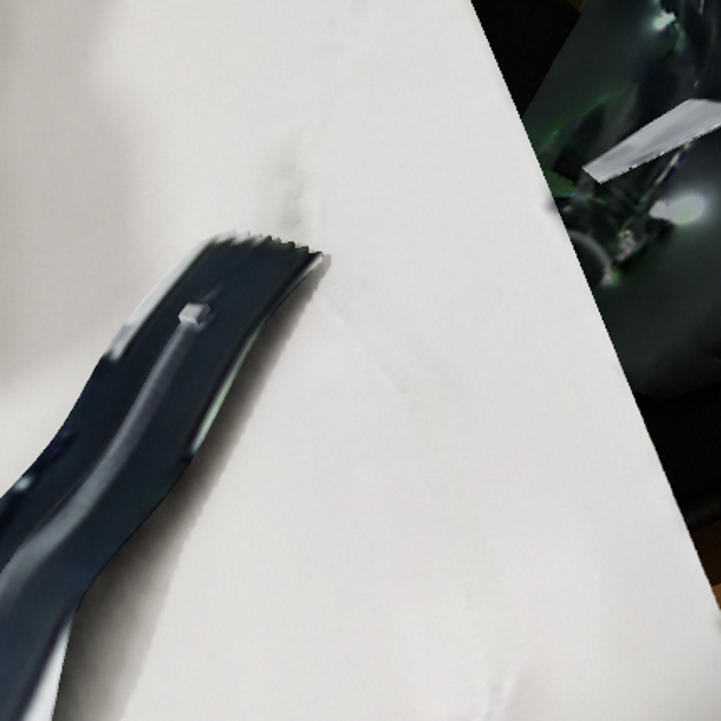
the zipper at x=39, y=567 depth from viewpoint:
288mm
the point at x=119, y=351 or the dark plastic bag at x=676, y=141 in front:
The point at x=119, y=351
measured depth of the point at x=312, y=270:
322mm
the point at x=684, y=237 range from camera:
570mm
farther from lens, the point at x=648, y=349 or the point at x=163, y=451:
The point at x=648, y=349
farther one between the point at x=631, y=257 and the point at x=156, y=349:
The point at x=631, y=257
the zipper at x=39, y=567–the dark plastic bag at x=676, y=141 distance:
332mm
